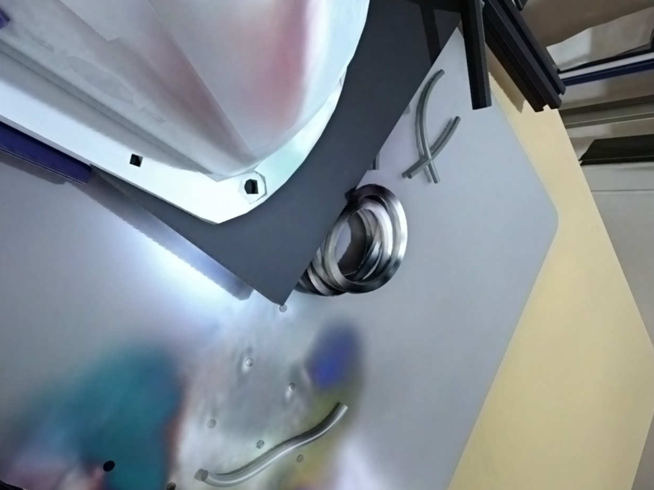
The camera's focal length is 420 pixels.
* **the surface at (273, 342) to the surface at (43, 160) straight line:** 0.163 meters
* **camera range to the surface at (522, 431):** 0.506 meters
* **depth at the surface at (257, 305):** 0.264 meters
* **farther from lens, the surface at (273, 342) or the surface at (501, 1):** the surface at (501, 1)
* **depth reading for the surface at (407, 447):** 0.360 meters
